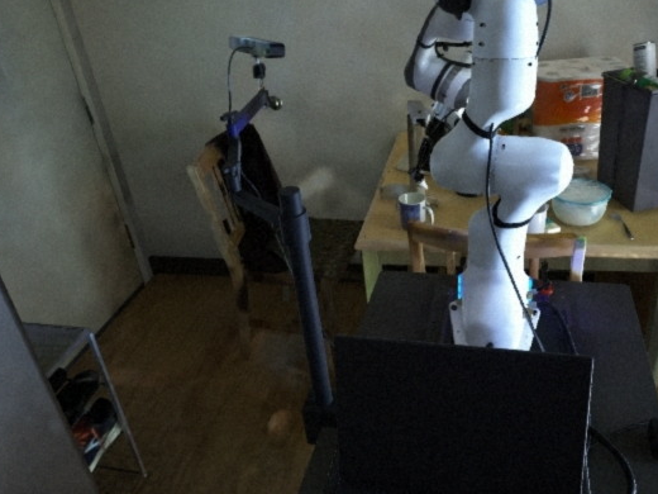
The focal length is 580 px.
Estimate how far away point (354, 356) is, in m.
0.783
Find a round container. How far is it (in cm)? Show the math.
Location: (563, 214)
Endpoints: (554, 211), (603, 213)
Apparent size = √((603 − 554)² + (213 − 211)²) = 49 px
Physical size ≈ 12.9 cm
Distance from the camera = focal length × physical size ÷ apparent size = 580 × 12.9 ÷ 49 = 152.7 cm
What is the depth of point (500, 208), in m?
1.076
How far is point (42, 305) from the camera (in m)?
2.301
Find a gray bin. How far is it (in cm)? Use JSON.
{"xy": [648, 151], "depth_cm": 156.6}
